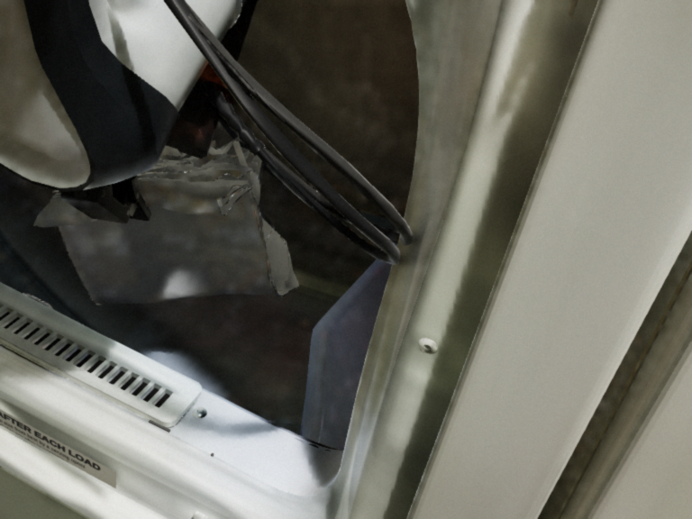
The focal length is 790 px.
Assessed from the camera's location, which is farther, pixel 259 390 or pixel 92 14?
pixel 259 390

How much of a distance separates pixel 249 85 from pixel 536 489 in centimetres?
19.7

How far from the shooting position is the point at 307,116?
1033mm

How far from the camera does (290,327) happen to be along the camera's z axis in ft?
2.891

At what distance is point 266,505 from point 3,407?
19.0cm

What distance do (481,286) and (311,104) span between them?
752 millimetres

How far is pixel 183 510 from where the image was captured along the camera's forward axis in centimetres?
49.2

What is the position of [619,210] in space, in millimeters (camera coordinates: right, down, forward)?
(86, -15, 249)

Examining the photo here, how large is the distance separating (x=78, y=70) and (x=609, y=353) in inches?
8.34

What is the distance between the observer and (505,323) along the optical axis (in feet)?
0.945

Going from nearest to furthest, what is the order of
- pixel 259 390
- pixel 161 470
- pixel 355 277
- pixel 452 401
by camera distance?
pixel 452 401
pixel 161 470
pixel 259 390
pixel 355 277

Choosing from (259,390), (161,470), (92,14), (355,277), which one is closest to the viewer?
(92,14)

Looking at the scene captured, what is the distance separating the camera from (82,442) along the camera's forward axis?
19.72 inches

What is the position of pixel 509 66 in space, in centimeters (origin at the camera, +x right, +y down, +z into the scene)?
(5.4, -6.4, 26.1)

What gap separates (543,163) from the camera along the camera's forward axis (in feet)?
0.828

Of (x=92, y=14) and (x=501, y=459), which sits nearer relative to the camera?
(x=92, y=14)

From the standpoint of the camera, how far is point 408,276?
343mm

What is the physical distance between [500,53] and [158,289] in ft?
1.624

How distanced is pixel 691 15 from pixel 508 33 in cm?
6.0

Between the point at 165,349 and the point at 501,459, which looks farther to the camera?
the point at 165,349

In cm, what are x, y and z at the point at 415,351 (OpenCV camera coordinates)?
(3.0, 3.9, 33.8)

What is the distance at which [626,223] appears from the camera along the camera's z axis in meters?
0.250

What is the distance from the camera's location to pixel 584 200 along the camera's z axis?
25.2 centimetres
